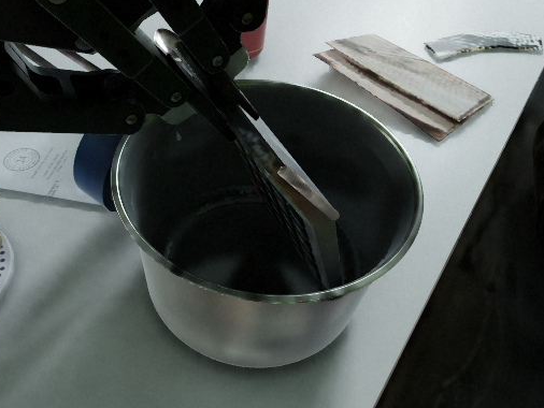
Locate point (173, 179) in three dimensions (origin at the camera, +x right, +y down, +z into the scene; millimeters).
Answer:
(-71, -17, 327)

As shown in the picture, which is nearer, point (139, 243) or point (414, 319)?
point (139, 243)

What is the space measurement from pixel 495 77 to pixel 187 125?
0.428 metres

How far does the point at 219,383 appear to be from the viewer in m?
0.279

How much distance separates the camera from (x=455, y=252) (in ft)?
2.143

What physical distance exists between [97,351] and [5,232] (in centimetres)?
12.3

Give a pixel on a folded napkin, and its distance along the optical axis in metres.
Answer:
[417, 95], 0.490 metres

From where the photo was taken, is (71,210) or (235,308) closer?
(235,308)

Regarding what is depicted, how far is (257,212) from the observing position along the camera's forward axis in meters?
0.370

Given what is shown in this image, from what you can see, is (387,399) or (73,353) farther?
(387,399)

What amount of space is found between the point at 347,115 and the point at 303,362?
6.45 inches

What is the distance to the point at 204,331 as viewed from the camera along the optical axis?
0.833 ft

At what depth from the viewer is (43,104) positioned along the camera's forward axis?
0.152 m

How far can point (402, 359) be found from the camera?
0.539 metres

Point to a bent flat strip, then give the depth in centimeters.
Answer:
[528, 42], 62.8 centimeters

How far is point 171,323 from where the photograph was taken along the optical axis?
277 millimetres

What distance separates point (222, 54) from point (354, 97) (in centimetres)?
35.2

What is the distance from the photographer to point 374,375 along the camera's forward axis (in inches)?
11.60

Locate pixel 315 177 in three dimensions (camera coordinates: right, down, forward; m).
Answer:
(0.033, -0.020, 0.354)
